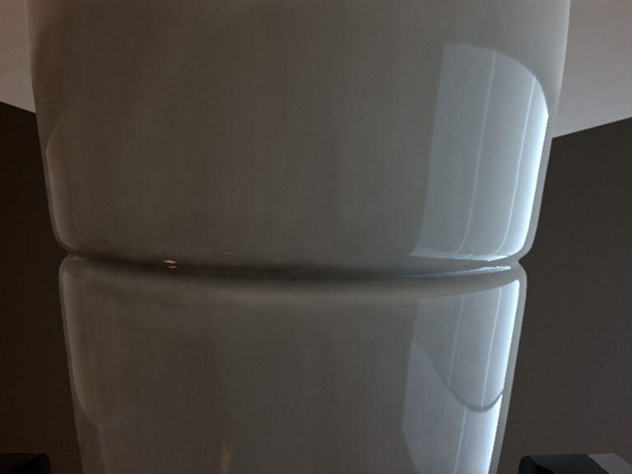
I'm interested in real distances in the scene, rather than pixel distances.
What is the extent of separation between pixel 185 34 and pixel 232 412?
0.03 m

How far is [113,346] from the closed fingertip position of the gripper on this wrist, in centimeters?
5.2

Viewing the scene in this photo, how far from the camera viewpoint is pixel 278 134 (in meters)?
0.04

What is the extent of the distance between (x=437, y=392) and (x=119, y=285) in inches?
1.22

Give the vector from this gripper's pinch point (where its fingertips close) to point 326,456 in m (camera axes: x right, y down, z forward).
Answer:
(0.006, -0.023, -0.041)

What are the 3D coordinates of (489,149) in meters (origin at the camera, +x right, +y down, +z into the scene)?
(0.015, -0.008, 0.046)

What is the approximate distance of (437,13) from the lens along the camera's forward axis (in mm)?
41

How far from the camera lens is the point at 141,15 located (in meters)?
0.04

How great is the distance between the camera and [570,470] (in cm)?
7.8

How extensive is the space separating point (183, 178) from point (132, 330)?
15mm

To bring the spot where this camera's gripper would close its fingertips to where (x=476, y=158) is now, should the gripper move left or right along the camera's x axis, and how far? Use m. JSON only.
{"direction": "right", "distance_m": 0.019}

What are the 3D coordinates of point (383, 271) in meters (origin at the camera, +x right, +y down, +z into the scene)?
(0.006, 0.003, 0.045)

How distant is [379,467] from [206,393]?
1.7 centimetres

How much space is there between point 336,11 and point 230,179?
0.050 feet

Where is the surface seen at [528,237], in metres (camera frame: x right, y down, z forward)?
(0.023, 0.000, 0.056)

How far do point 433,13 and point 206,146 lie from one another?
0.069 ft

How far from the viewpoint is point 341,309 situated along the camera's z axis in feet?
0.14

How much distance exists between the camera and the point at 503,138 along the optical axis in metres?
0.05

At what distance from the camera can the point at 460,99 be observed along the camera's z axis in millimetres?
44

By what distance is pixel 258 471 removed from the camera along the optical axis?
4.6cm

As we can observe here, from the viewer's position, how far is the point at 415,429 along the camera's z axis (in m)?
0.05
